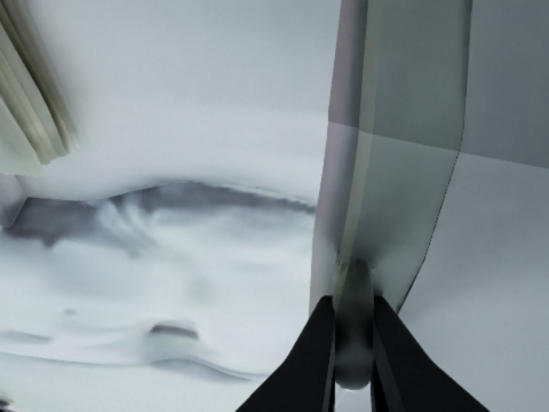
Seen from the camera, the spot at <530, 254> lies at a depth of 10.9 centimeters.
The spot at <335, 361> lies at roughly 10.7 centimeters from the camera.
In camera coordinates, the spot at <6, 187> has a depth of 37.5 centimeters.
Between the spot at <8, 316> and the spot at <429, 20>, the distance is 46.8 centimeters.
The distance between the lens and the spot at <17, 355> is 59.1 centimeters.
